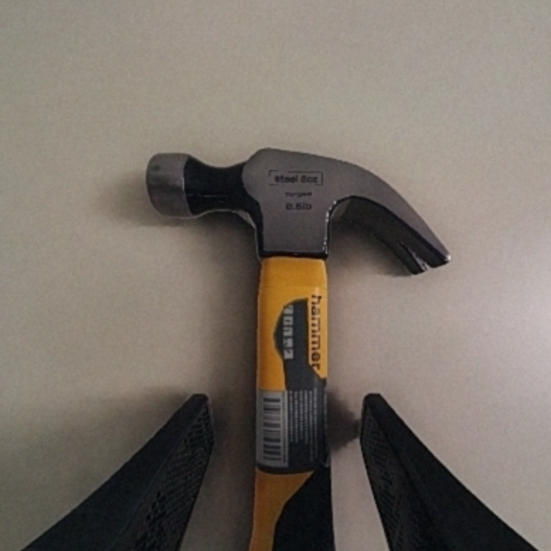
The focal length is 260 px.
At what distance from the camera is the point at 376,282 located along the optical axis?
0.107 metres

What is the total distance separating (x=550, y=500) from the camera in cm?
8.6

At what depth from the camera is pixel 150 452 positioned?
0.215 ft

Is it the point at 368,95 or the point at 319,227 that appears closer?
the point at 319,227

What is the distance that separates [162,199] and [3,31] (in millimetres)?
126

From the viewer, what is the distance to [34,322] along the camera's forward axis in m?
0.111

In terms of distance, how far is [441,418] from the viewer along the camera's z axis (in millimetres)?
94

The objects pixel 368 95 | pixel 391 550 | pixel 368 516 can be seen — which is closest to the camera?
pixel 391 550

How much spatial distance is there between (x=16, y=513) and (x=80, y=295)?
8.3cm

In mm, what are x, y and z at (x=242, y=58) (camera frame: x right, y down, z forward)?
(-14, -99, 132)

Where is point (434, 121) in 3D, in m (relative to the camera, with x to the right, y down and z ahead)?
(0.074, -0.070, 0.121)

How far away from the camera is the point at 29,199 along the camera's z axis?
12.2 cm

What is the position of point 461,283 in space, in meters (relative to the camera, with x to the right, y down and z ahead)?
(0.080, 0.005, 0.105)

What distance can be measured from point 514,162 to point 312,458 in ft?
0.500

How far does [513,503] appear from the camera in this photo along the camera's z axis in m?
0.086

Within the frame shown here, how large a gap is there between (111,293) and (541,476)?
18.8cm

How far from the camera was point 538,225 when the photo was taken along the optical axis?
0.108 meters

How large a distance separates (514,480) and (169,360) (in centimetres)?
14.6

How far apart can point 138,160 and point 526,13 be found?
201 millimetres

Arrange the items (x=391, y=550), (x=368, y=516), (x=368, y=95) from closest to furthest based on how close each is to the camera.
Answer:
(x=391, y=550), (x=368, y=516), (x=368, y=95)

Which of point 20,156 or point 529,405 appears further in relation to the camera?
point 20,156

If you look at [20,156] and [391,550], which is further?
[20,156]

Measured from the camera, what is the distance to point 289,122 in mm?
124
